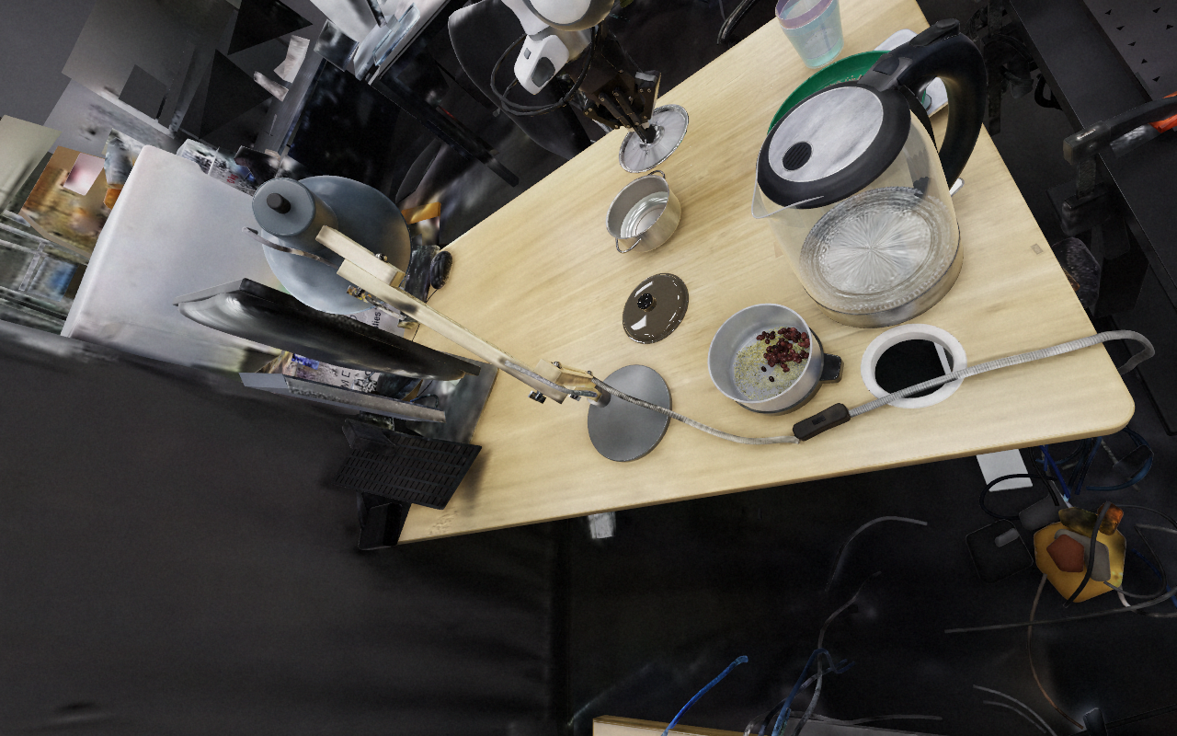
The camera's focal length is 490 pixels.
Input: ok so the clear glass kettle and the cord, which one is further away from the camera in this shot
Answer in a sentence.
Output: Of the clear glass kettle and the cord, the one sitting further away is the cord.
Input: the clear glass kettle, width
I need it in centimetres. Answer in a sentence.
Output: The breadth of the clear glass kettle is about 22.2 centimetres.
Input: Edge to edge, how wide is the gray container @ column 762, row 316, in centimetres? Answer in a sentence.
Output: The width of the gray container @ column 762, row 316 is about 13.6 centimetres.
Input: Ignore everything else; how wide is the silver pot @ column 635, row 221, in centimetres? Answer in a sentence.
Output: Edge to edge, the silver pot @ column 635, row 221 spans about 12.1 centimetres.
